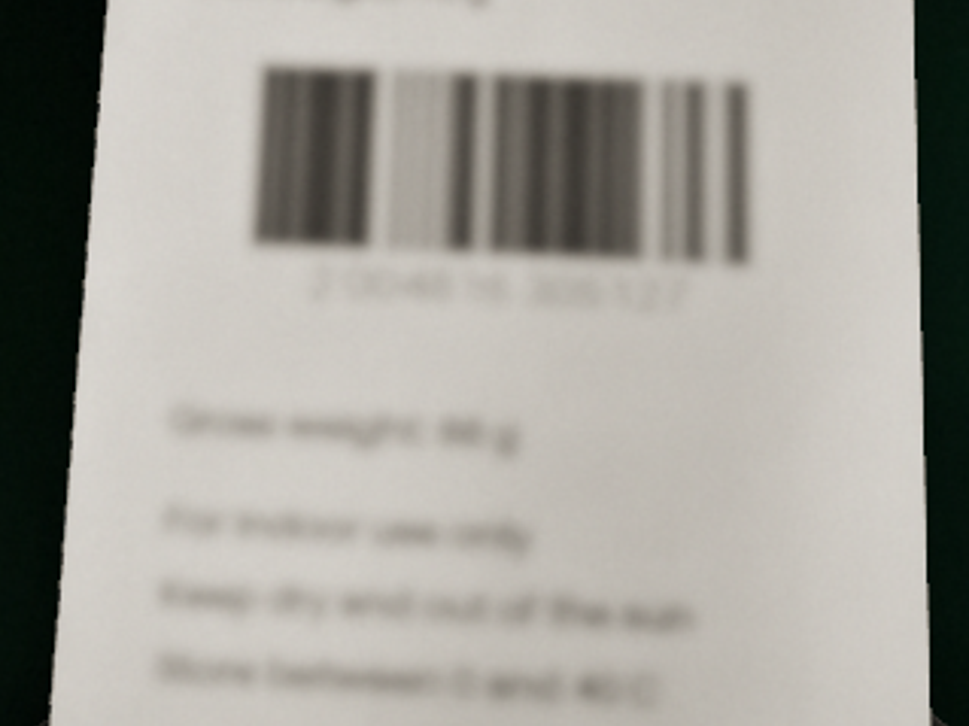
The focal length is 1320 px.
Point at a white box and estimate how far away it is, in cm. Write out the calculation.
Location: (408, 429)
Endpoints: (82, 305), (919, 305)
Apparent size = 919 - 82 = 837 px
True size: about 6.0 cm
Distance = focal length * true size / apparent size = 1320 * 6.0 / 837 = 9.5 cm
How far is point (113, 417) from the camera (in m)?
0.094
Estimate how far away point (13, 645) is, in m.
0.120
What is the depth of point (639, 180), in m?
0.096
